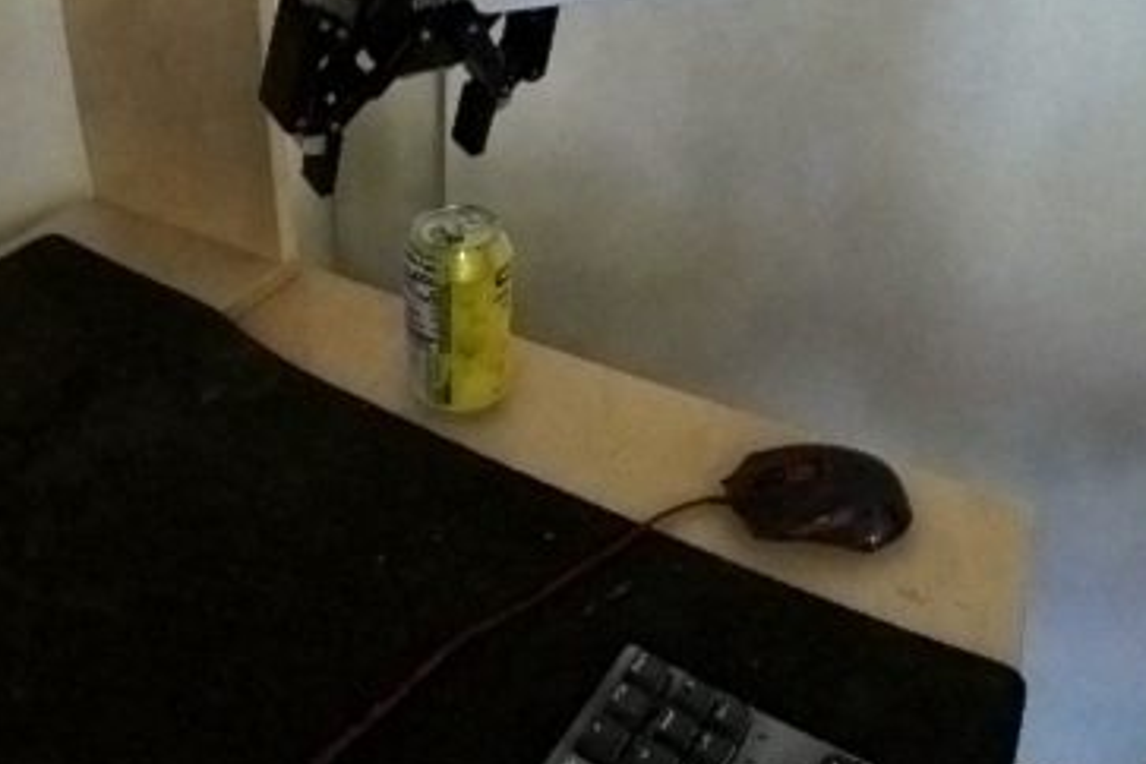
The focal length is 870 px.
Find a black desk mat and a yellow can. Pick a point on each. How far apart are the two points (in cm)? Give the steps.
Black desk mat: at (197, 610), depth ≈ 41.3 cm
Yellow can: at (471, 257), depth ≈ 49.5 cm
Difference across the image ≈ 23.2 cm
Depth difference = 49.5 - 41.3 = 8.2 cm
Straight-line distance = √(difference across the image² + depth difference²) = √(23.2² + 8.2²) = 24.6 cm
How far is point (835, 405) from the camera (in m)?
0.894
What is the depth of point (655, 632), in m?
0.411
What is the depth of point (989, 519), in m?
0.471
